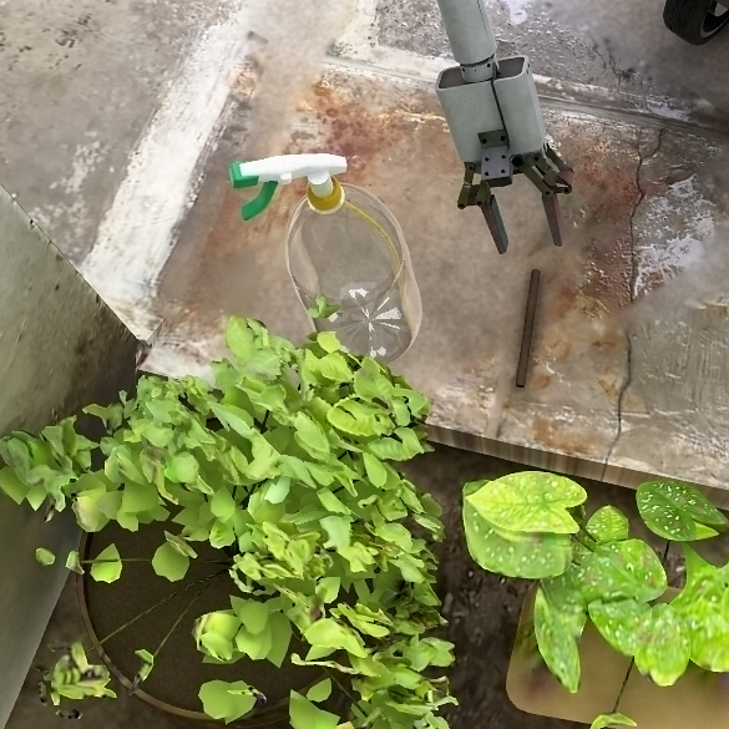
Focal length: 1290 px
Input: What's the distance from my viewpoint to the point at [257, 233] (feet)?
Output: 4.8 ft.
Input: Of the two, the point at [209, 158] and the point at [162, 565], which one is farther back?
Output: The point at [209, 158].
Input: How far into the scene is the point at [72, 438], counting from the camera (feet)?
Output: 3.9 ft.
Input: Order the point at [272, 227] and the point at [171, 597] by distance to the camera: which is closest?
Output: The point at [171, 597].
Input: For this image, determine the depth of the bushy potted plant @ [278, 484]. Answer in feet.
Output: 3.6 ft.
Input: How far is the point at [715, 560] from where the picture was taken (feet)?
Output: 4.6 ft.
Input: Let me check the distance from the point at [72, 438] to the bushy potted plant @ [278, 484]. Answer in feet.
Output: 0.7 ft.
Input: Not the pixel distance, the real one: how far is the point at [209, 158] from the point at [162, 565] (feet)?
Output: 1.9 ft.
